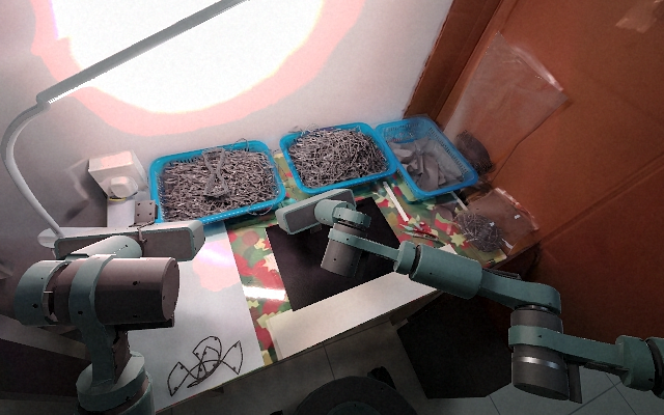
Prompt: How far from the camera would you say the clear plastic bag at (x=501, y=88) is in meters?
Response: about 0.717 m

Prompt: Report the point-to-point distance between the white desk lamp at (x=9, y=133) and the blue basket at (x=471, y=173). Give it in meters.
Response: about 0.929 m

Prompt: What's the spatial distance between the clear plastic bag at (x=501, y=88) and point (x=120, y=281) in meters?
Response: about 0.838 m

Prompt: Next: point (x=623, y=293) or the white desk lamp at (x=9, y=133), which is closer to the camera?
Response: the white desk lamp at (x=9, y=133)

Prompt: hey which is further back, point (x=334, y=63) or the blue basket at (x=471, y=173)
Response: the blue basket at (x=471, y=173)

Prompt: How far does point (x=247, y=404) lie from the point of view of this shot in meters?
Response: about 1.104 m

